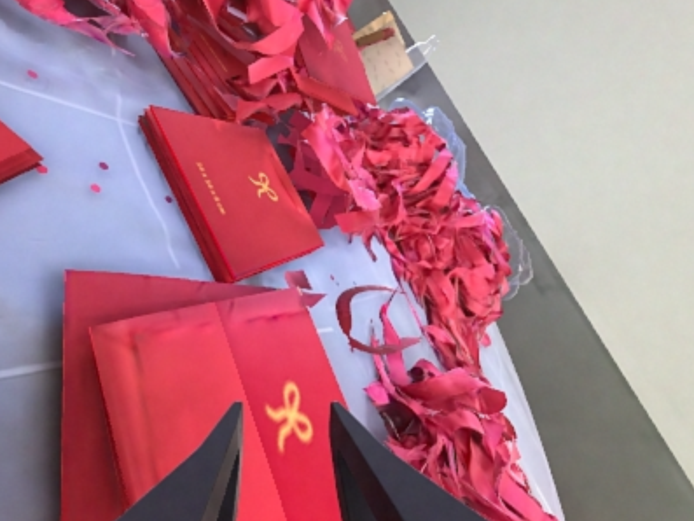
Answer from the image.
how about the surface at [95, 298], is it farther than 0.07 m from the camera
Return a boolean. -> True
Estimate how far from the lens the flat red packaging at [268, 233] is. [m] -> 0.264 m
please estimate depth for the surface at [334, 292]
[m] -> 0.354 m
Is the surface at [200, 361] less than 0.1 m from the camera? Return a boolean. -> False
Tell me the distance from the viewpoint to the surface at [541, 385]. [m] -> 1.167 m
Is the surface at [451, 229] at a shallower depth than the surface at [102, 448]? Return a boolean. -> False
